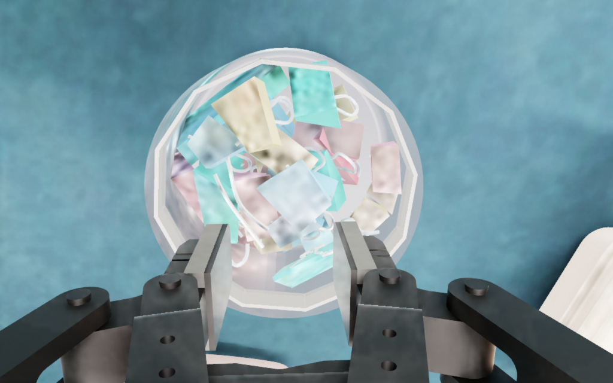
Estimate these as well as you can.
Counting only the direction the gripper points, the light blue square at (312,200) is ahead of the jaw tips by 3.5 cm.
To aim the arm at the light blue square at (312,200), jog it 1.1 cm to the right and 0.7 cm up.
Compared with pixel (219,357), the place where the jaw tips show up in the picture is higher.
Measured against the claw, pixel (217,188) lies left.
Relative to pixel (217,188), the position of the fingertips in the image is lower.
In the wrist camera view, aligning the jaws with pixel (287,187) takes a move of 0.2 cm to the right and 1.2 cm up.
